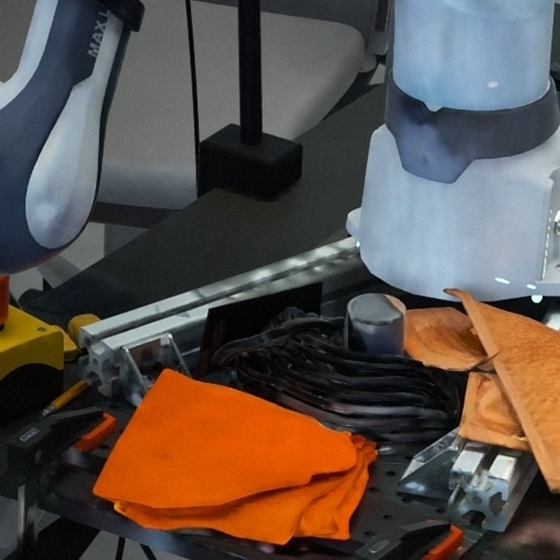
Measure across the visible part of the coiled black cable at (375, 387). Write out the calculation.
Physical size ≈ 15.2 cm
Edges: (250, 337), (457, 420)
Size in the image = √((457 - 250)² + (420 - 337)²) = 223 px
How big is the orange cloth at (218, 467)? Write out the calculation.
Physical size ≈ 16.9 cm
Edges: (121, 435), (352, 512)
Size in the image = √((352 - 121)² + (512 - 435)²) = 243 px
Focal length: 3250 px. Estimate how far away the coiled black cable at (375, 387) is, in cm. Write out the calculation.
Depth = focal length × physical size / size in the image = 3250 × 15.2 / 223 = 221.5 cm
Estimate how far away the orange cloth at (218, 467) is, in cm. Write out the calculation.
Depth = focal length × physical size / size in the image = 3250 × 16.9 / 243 = 226.0 cm
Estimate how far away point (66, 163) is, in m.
1.768
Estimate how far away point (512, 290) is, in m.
2.298
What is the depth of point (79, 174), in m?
1.779
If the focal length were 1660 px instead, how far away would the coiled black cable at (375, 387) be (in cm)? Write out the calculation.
Depth = focal length × physical size / size in the image = 1660 × 15.2 / 223 = 113.1 cm
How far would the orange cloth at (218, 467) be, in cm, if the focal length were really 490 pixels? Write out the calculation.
Depth = focal length × physical size / size in the image = 490 × 16.9 / 243 = 34.1 cm
